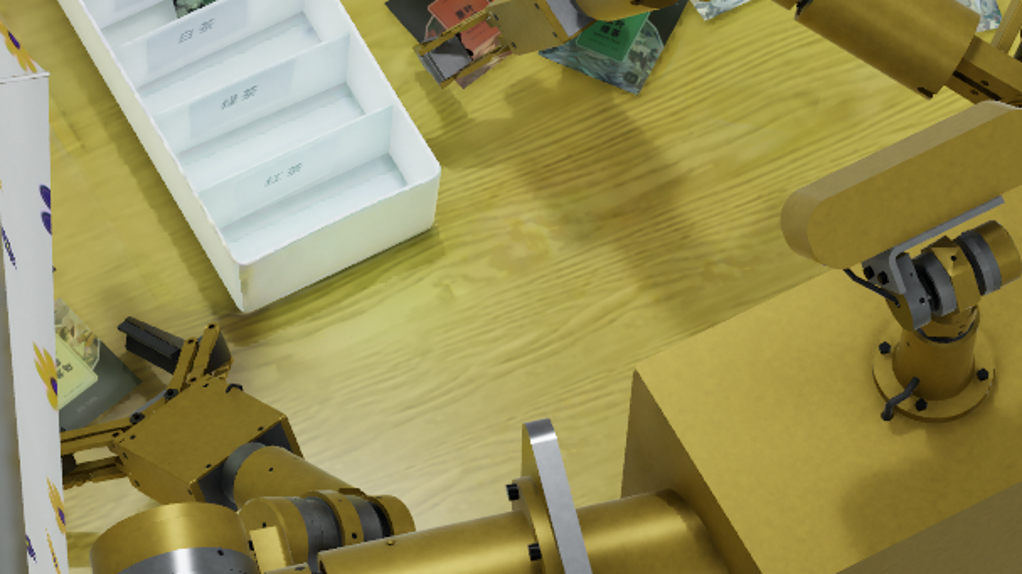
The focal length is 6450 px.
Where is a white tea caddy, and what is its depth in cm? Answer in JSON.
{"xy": [241, 79], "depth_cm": 444.9}
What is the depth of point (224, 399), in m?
4.250
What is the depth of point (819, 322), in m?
3.777
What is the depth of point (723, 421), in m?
3.741
